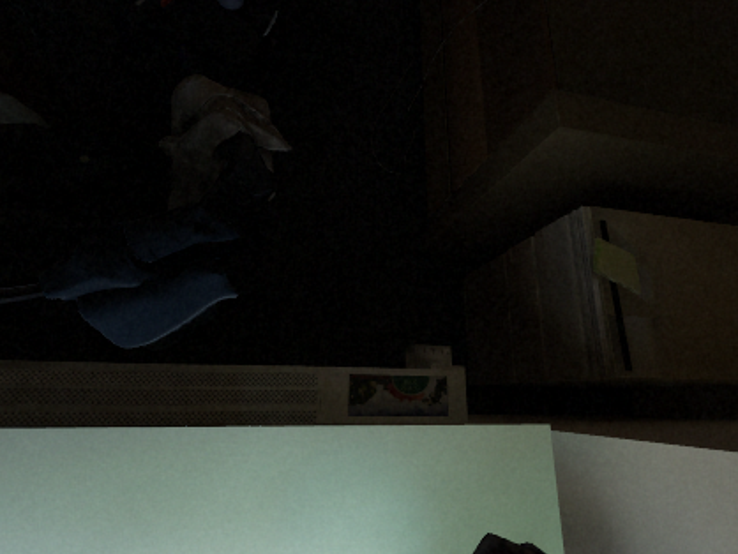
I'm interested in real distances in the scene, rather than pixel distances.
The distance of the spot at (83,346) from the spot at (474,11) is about 1.5m.
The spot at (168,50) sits 0.8m from the camera.
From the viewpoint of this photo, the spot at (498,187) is 1.1m away.
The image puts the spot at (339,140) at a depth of 1.6m.
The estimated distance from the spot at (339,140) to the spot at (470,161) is 0.6m.
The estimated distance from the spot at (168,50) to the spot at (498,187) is 0.8m.
